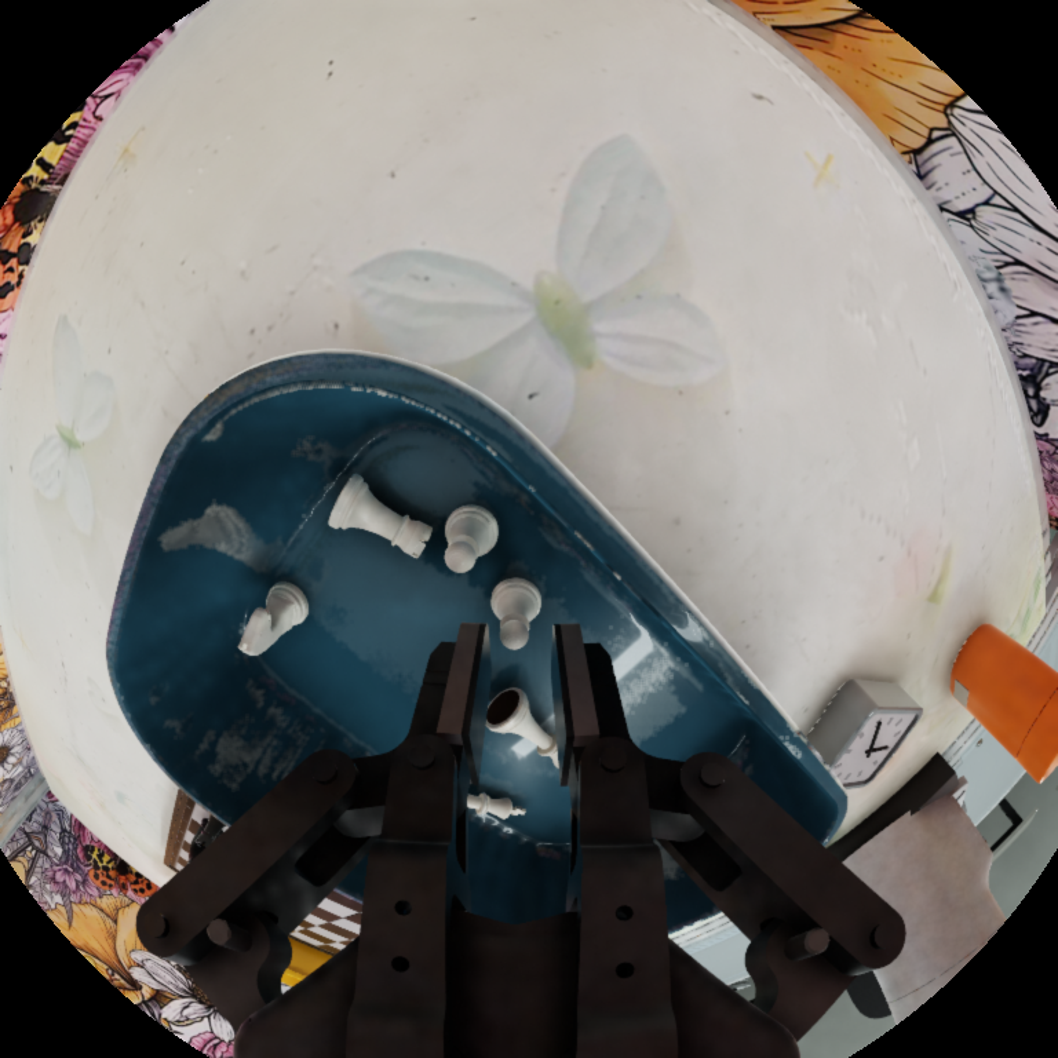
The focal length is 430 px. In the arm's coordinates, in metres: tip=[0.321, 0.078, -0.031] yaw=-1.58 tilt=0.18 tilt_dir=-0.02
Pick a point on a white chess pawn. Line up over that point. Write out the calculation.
White chess pawn: pixel (510, 609)
Where the gripper would land: (521, 647)
Error right in the picture ≈ -0.003 m
Error up in the picture ≈ 0.006 m
Picture right, in the arm's axes = (cos(yaw), sin(yaw)) = (cos(-1.58), sin(-1.58)) = (-0.009, -1.000)
Picture up, in the arm's axes = (-sin(yaw), cos(yaw)) = (1.000, -0.009)
Move = error right · picture right + error up · picture up = -0.003 · (-0.009, -1.000) + 0.006 · (1.000, -0.009) = (0.006, 0.003) m
New position = tip + move = (0.321, 0.078) + (0.006, 0.003) = (0.327, 0.081) m
Length of the move = √(0.006² + 0.003²) = 0.007 m
Already lined up (within 0.02 m)? 0.007 < 0.02, so yes
